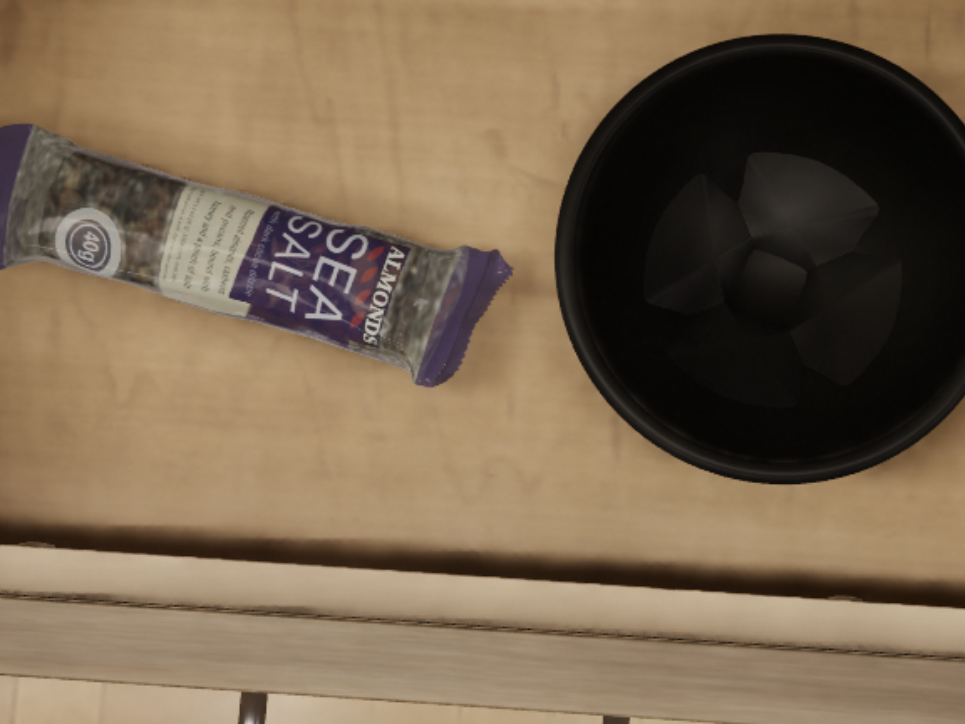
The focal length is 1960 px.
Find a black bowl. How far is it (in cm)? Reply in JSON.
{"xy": [872, 275], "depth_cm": 57.3}
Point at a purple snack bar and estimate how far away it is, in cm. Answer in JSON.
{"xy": [396, 322], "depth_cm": 57.3}
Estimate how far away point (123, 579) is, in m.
0.493
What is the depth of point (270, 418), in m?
0.587
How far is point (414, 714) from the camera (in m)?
1.264
